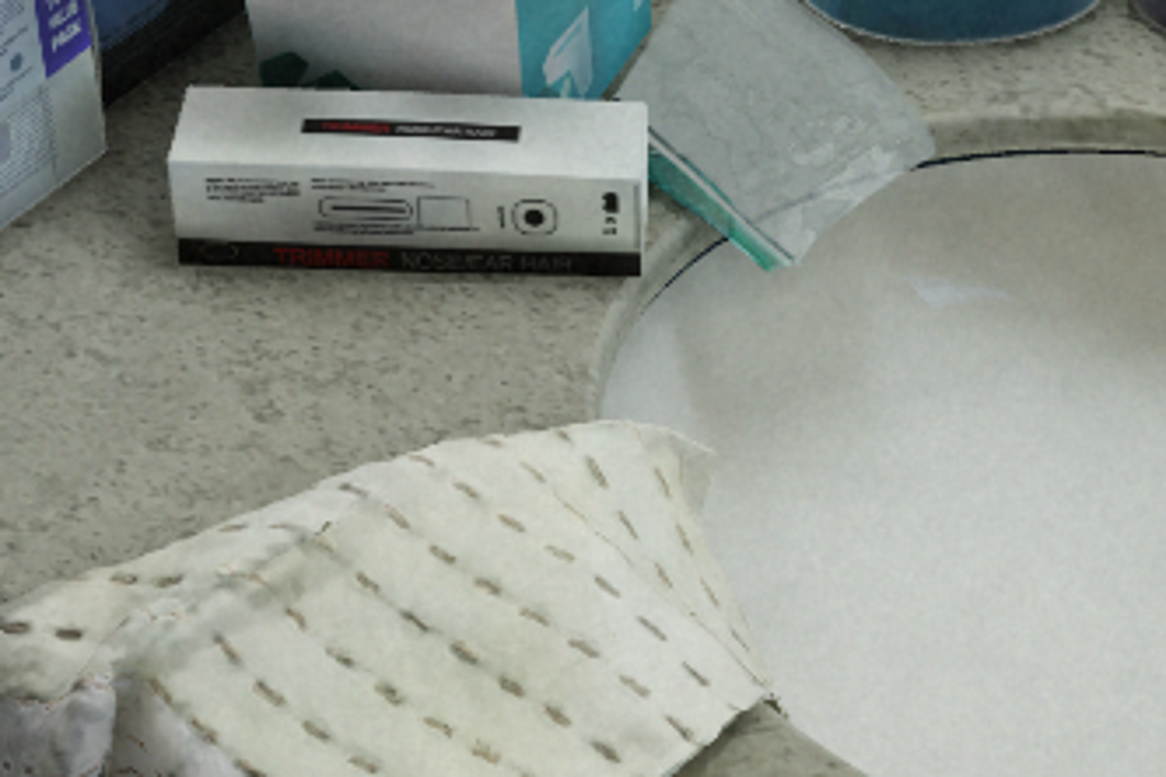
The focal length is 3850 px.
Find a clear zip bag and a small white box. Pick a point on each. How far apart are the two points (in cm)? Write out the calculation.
Clear zip bag: pixel (726, 124), depth ≈ 132.5 cm
Small white box: pixel (386, 211), depth ≈ 125.9 cm
Difference in the image plane ≈ 11.6 cm
Depth difference = 132.5 - 125.9 = 6.6 cm
Total distance = √(difference in the image plane² + depth difference²) = √(11.6² + 6.6²) = 13.3 cm
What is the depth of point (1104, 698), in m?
1.322
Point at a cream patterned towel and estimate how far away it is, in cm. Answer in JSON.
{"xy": [411, 638], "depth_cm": 112.5}
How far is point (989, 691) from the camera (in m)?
1.320
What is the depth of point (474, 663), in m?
1.119
